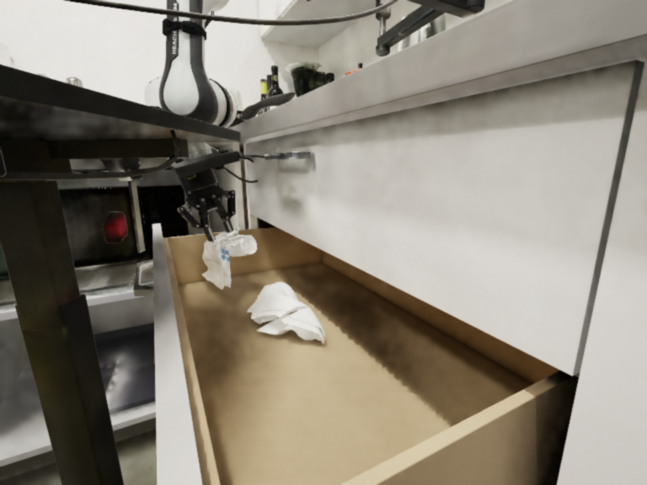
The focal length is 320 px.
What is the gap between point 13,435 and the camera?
861mm

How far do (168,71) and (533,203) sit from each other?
1.963 feet

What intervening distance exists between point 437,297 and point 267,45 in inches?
66.47

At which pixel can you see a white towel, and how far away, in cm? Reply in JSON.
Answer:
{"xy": [265, 304], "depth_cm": 62.7}

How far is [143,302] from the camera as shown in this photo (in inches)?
56.37

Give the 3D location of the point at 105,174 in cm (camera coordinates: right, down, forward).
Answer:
(-17.4, -5.4, 25.8)

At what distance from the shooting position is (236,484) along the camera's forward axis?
1.043 ft

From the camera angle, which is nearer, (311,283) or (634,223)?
(634,223)

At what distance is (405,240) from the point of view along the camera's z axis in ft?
1.147

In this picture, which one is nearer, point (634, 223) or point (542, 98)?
point (634, 223)

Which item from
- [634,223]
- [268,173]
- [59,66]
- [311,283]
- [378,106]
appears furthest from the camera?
[59,66]

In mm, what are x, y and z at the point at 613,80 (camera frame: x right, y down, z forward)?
(162, -90, 180)

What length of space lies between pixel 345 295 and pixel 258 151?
404mm

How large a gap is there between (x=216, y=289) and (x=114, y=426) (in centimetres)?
50.8

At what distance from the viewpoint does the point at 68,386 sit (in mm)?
534

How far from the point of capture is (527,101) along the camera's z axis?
8.74 inches

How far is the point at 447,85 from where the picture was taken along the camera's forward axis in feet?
0.782

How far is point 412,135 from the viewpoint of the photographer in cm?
32.2
